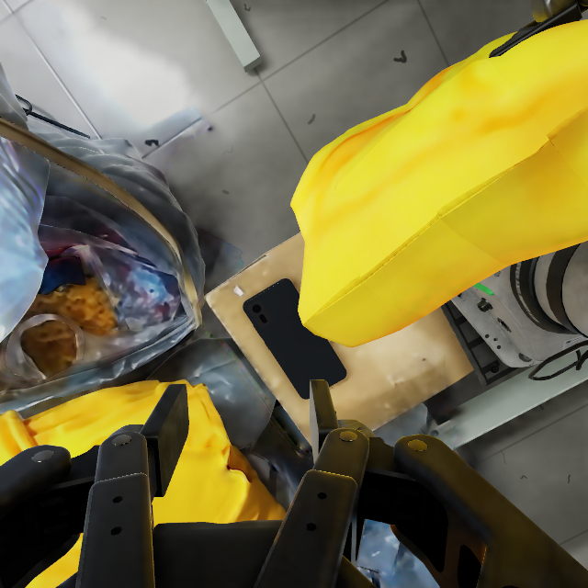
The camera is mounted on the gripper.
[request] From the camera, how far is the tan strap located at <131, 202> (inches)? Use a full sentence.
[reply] The tan strap located at <131, 202> has a depth from the camera of 24.8in.
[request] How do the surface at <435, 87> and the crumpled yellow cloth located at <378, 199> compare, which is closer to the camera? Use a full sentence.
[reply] In this photo, of the surface at <435, 87> and the crumpled yellow cloth located at <378, 199>, the one closer to the camera is the crumpled yellow cloth located at <378, 199>.
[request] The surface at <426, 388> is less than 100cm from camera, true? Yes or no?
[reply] Yes
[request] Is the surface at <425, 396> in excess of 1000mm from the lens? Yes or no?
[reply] No
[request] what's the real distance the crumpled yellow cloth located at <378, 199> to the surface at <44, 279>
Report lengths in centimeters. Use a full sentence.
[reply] The real-world distance between the crumpled yellow cloth located at <378, 199> and the surface at <44, 279> is approximately 57.5cm.
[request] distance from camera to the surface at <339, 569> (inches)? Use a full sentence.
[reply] The z-distance from the camera to the surface at <339, 569> is 3.1in.
